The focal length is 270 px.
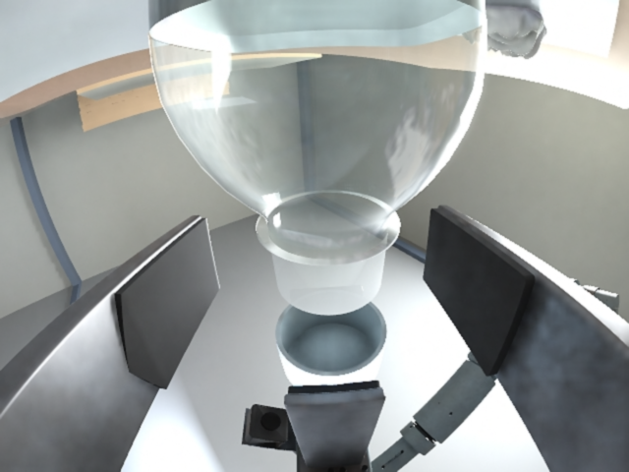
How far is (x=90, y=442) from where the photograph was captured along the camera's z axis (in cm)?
2.6

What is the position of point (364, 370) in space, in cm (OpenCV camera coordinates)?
(1.5, 4.0, 7.4)

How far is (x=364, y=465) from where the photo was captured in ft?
0.358

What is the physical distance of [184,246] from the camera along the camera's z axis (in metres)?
0.072

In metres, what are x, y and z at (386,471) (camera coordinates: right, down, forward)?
(0.084, 0.273, 0.225)

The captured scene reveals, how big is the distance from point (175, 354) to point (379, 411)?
0.208 ft

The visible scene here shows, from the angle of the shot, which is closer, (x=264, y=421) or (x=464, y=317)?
(x=464, y=317)

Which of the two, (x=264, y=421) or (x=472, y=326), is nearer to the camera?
(x=472, y=326)

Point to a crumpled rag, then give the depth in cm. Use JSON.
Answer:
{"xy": [522, 31], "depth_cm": 19.3}

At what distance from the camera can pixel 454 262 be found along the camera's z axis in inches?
2.85

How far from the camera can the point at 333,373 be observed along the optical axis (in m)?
0.072

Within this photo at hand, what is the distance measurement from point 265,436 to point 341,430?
0.081m

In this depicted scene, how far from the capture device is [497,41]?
0.785 ft

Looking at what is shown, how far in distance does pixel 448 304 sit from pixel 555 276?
0.040m

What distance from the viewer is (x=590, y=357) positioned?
0.024 metres

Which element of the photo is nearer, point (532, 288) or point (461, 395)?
point (532, 288)

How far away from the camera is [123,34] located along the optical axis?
0.800 ft

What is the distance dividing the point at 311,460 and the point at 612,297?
323mm
